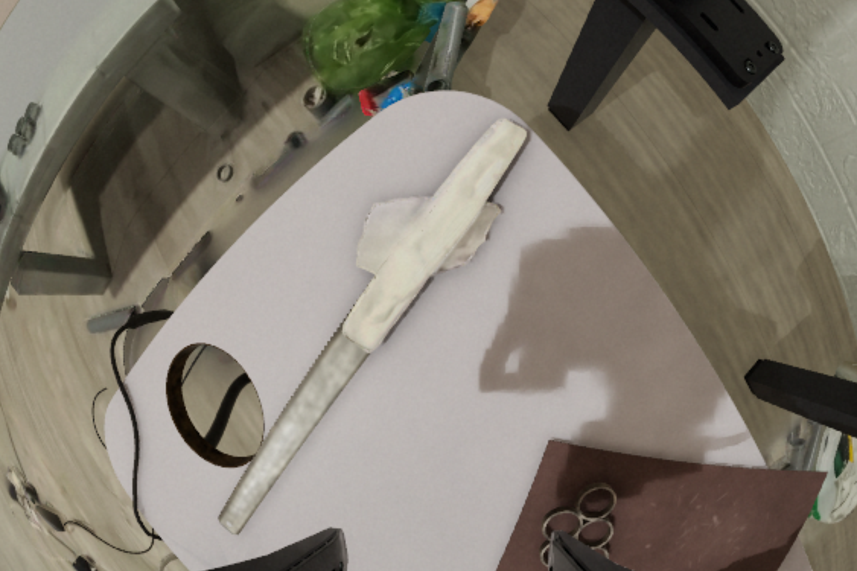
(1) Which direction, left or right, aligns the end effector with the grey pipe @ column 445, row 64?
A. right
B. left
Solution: B
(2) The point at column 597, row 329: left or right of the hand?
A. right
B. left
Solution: A
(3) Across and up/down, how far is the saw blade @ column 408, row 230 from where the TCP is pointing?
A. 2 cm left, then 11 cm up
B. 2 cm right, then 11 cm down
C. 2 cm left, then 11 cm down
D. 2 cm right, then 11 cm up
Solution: A
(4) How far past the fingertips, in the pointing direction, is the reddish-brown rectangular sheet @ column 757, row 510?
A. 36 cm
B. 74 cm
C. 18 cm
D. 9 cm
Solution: D
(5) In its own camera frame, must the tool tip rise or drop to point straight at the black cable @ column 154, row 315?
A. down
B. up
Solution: B
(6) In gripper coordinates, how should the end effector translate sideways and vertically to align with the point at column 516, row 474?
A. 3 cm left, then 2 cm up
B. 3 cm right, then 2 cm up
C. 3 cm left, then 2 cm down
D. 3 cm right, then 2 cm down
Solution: D
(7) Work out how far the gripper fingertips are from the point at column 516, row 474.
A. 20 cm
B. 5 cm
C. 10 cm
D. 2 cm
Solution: C
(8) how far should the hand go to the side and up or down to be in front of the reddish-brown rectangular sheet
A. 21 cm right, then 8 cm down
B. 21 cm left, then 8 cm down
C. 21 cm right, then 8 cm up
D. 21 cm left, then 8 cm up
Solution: A
